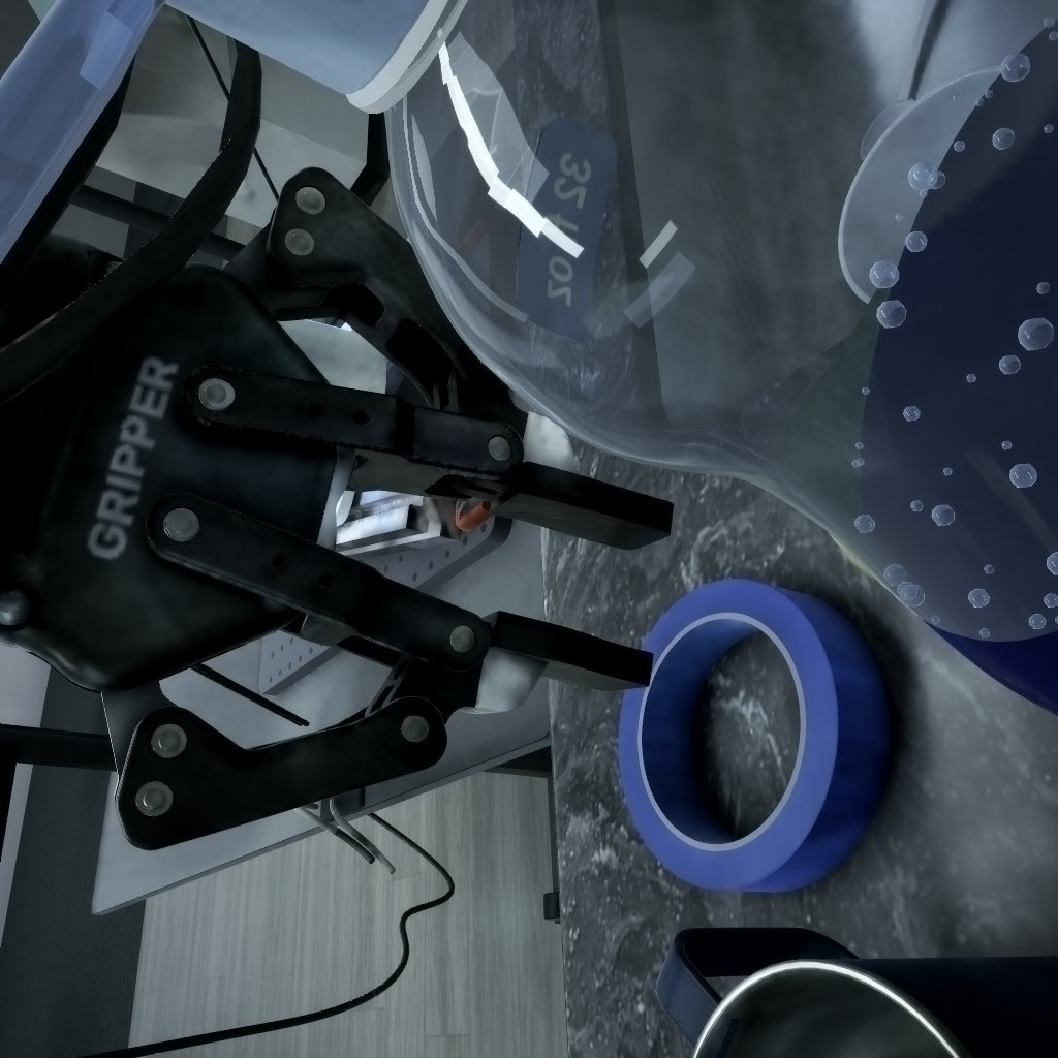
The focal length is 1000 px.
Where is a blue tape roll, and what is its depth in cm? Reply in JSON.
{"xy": [692, 632], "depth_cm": 36.8}
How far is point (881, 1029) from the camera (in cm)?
25.6
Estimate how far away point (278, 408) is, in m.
0.187
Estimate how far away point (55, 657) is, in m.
0.173
